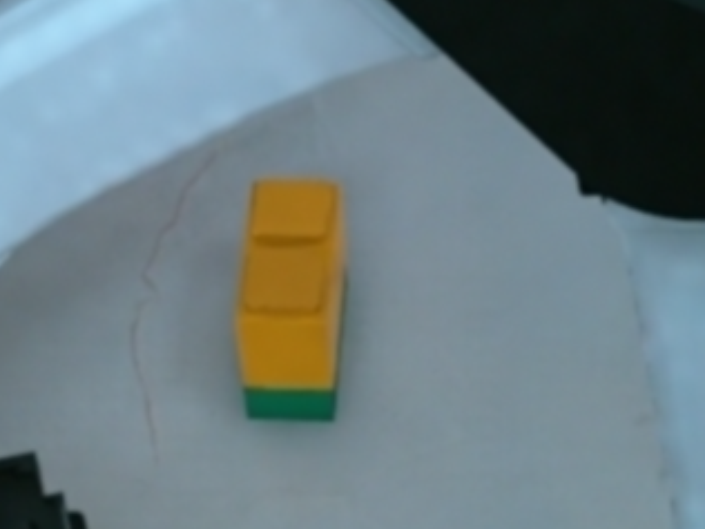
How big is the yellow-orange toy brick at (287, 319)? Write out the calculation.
Actual span ≈ 5.2 cm
Edges: (287, 247), (287, 388)
Span in the image = 388 - 247 = 141 px
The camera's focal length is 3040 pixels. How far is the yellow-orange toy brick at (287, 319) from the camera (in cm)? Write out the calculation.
Depth = focal length × actual span / span in the image = 3040 × 5.2 / 141 = 112.1 cm
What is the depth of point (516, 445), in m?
1.084
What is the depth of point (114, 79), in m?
0.698
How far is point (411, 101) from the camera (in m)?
1.193
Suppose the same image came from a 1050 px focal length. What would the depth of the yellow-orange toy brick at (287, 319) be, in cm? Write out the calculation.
Depth = focal length × actual span / span in the image = 1050 × 5.2 / 141 = 38.7 cm
